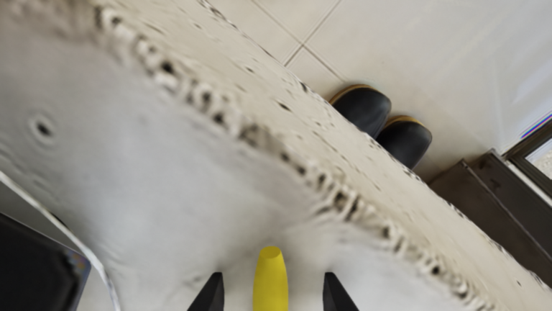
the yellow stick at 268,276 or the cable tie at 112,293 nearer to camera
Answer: The yellow stick is closest.
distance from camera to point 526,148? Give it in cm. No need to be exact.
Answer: It's 72 cm away.
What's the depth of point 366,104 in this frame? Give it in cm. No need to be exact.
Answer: Depth: 62 cm.
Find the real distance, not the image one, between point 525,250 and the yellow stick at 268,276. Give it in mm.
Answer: Looks like 589 mm.
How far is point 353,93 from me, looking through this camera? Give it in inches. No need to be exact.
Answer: 24 in from the camera.
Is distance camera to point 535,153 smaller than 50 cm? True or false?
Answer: False.
